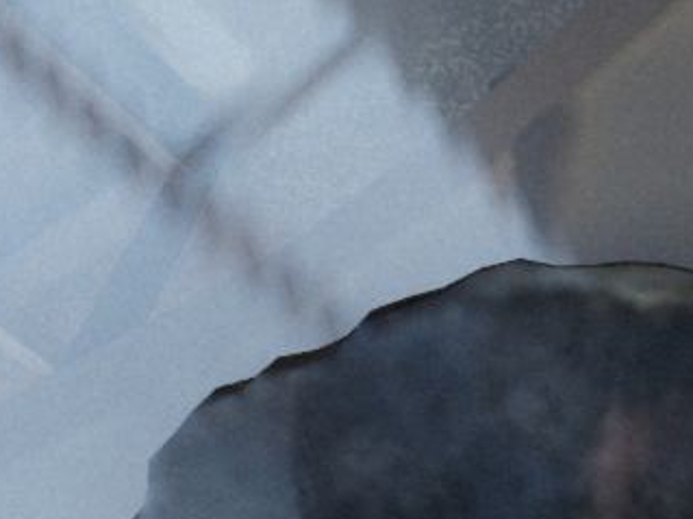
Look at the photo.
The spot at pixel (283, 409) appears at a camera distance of 4.3 inches.
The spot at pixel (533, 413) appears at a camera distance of 4.0 inches.
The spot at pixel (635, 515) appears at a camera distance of 4.2 inches.
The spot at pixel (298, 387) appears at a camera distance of 4.2 inches.
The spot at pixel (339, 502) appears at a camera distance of 4.5 inches.
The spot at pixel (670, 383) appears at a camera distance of 3.9 inches.
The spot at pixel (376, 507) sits 4.4 inches from the camera.
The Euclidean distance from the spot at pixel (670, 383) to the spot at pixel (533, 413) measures 0.7 inches.
